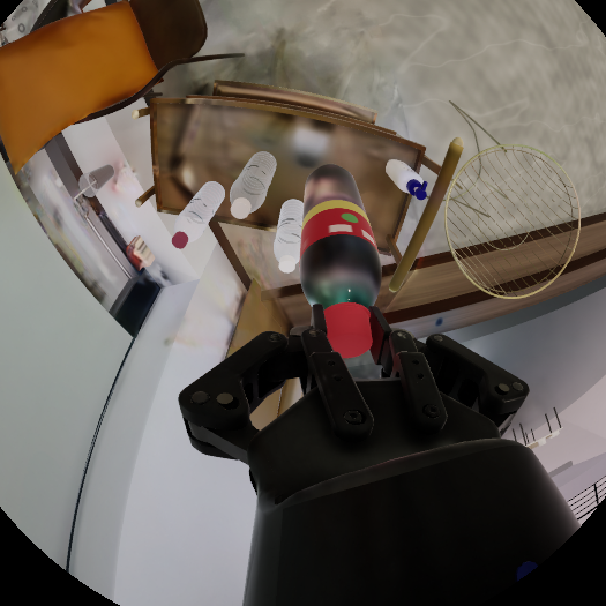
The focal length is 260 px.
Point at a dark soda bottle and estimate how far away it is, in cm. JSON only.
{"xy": [336, 255], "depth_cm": 16.7}
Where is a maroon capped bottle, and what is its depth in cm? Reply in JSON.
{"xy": [204, 204], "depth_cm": 52.0}
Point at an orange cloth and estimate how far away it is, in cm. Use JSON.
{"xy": [84, 62], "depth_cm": 38.5}
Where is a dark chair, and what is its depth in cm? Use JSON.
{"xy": [165, 10], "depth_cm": 46.7}
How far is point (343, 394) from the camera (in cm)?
7.5
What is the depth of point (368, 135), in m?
0.521
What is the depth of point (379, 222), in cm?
66.3
